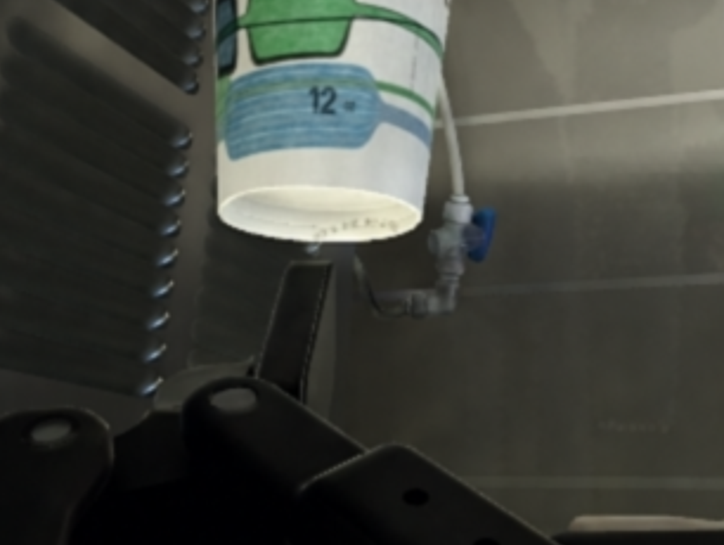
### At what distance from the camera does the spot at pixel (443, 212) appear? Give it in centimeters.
about 58.7 cm

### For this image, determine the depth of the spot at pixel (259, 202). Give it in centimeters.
about 31.3 cm

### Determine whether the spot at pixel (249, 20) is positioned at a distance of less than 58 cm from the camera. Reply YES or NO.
YES

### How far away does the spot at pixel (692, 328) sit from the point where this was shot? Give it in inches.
about 20.1 in

